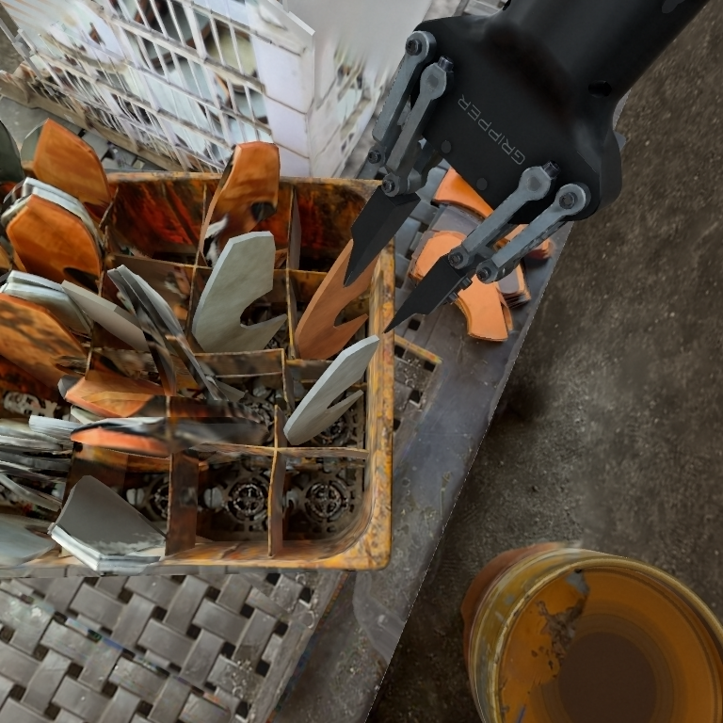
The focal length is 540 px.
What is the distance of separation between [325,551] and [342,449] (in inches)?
3.24

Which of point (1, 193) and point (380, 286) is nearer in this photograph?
point (380, 286)

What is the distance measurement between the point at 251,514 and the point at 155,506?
8.4 centimetres

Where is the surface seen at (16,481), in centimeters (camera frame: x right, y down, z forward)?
(-26.8, 9.3, 41.7)

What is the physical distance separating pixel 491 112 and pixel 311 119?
239 millimetres

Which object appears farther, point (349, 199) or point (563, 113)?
point (349, 199)

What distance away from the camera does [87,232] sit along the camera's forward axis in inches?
14.08

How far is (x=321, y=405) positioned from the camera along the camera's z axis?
36.9 cm

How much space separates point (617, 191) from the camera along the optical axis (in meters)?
0.190

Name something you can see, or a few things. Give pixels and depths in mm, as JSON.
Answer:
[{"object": "white slatted basket", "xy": [313, 118], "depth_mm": 396}]

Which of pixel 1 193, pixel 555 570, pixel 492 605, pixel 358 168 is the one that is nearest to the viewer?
pixel 1 193

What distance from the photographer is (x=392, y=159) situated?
213mm

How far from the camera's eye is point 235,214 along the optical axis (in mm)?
387

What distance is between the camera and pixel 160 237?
1.642 ft

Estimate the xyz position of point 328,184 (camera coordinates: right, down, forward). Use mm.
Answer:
(-26, -137, 416)

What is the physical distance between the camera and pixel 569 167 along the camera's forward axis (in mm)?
179

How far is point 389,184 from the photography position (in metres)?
0.223

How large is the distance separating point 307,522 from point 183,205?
0.948 feet
